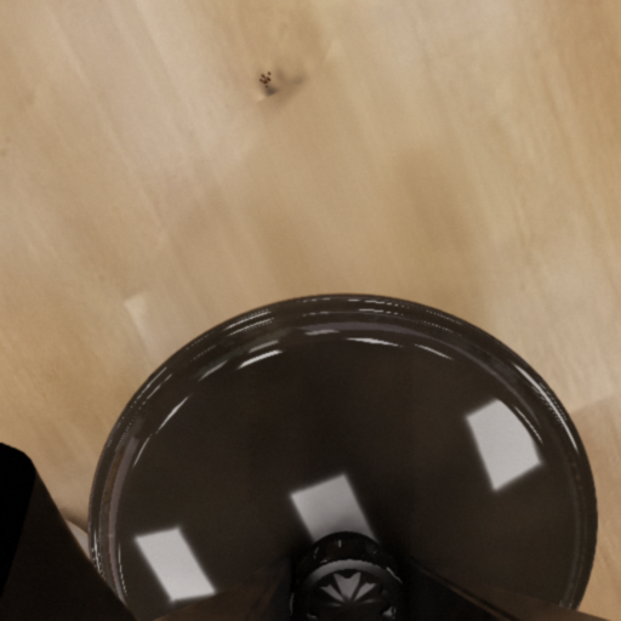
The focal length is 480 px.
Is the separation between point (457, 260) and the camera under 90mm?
no
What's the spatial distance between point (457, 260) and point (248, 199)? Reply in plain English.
The distance is about 81mm.
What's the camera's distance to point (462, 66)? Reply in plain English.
166mm.
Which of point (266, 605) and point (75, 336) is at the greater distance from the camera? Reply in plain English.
That would be point (75, 336).
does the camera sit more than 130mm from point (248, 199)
yes
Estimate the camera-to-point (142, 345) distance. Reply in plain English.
186mm or so.
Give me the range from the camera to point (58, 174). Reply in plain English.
172mm or so.
